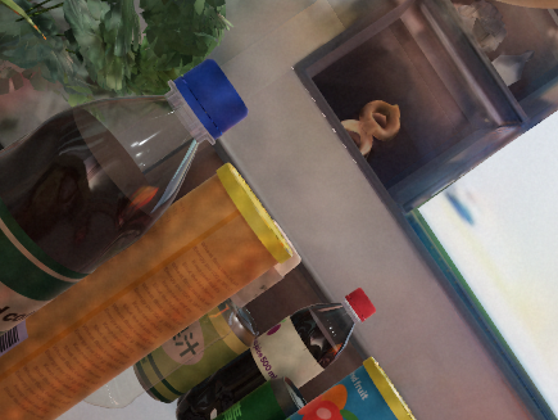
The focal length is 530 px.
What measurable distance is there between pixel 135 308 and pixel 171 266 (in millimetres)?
31

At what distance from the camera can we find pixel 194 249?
0.975 ft

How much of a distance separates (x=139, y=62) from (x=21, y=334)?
1160 millimetres

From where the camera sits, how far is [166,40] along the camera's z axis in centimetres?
112.9

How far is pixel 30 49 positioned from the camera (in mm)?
1164

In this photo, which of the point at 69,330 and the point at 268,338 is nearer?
the point at 69,330

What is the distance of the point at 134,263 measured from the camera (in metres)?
0.301

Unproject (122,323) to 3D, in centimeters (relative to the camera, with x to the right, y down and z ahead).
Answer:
(-8.8, 6.3, 30.0)

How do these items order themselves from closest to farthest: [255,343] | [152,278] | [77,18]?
[152,278]
[255,343]
[77,18]

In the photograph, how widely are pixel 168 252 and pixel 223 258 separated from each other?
0.102 ft

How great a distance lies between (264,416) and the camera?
18.54 inches

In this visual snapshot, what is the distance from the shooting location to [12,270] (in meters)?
0.203

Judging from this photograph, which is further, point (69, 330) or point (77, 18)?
point (77, 18)

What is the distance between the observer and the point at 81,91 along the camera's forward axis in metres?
1.335

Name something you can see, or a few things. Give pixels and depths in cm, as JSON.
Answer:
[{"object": "dark bottle", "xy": [32, 235], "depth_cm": 20.0}]

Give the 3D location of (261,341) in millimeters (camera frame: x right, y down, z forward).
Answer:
(-18, 132, 540)

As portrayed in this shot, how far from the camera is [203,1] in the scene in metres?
1.008
